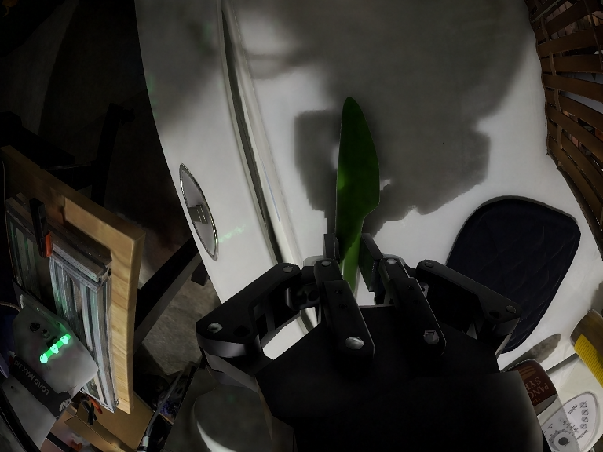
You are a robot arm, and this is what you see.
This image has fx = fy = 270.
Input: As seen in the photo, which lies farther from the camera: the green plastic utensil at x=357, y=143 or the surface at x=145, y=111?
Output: surface at x=145, y=111
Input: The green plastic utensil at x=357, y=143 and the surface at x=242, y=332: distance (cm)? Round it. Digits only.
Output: 11
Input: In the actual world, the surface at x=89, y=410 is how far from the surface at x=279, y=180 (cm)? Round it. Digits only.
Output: 79
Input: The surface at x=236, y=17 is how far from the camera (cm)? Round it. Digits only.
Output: 14
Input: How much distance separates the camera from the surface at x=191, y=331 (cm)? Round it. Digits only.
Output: 143
